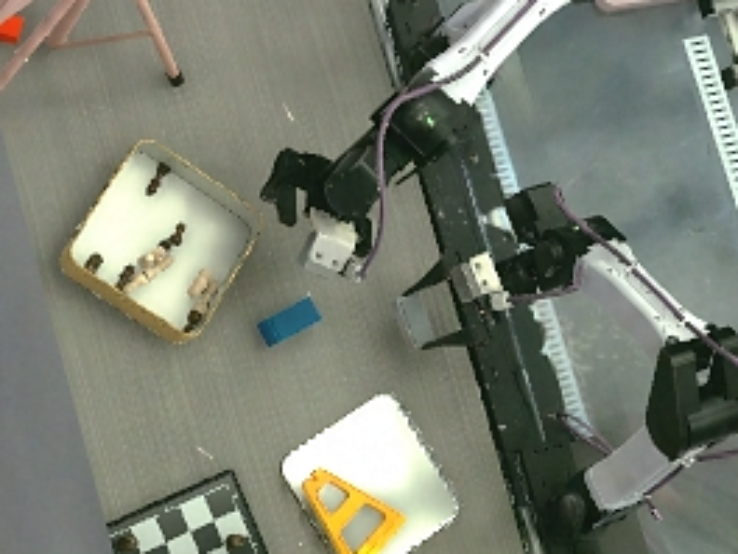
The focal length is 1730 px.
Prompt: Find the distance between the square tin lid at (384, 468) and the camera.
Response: ~213 cm

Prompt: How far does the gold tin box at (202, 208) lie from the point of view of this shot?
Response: ~211 cm

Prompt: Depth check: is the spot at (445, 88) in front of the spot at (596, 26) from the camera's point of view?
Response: Yes

